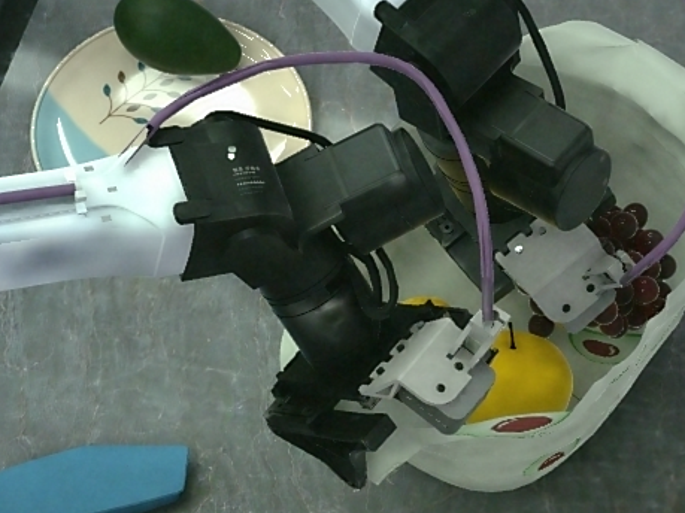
<question>Set the gripper width for the dark green avocado near (203,45): how wide is it? Use m. Number only.</question>
<answer>0.06</answer>
<question>Figure out the length of the dark green avocado near (203,45). Use m. Number only.</question>
<answer>0.10</answer>
<question>Camera distance of the dark green avocado near (203,45)? Use m. Number only.</question>
<answer>1.63</answer>
